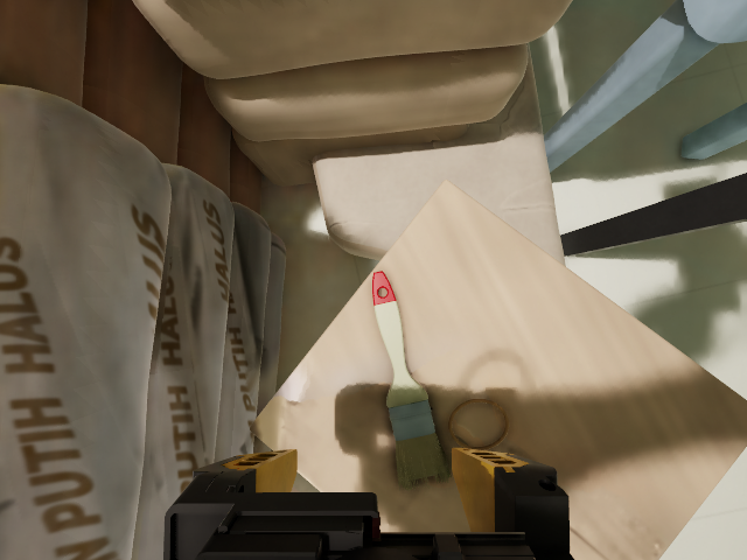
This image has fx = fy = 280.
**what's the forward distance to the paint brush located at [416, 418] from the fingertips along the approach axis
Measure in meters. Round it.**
0.08 m

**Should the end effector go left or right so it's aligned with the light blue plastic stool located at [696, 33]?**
Right

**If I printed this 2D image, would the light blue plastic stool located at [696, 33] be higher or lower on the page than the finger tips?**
Higher

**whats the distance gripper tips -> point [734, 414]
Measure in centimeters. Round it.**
33 cm

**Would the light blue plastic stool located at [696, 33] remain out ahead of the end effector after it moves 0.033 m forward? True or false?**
True

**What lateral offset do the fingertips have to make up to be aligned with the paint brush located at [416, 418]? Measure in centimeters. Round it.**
4 cm to the right

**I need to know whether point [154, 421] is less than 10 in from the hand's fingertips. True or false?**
True

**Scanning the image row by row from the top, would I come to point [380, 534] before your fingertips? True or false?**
False

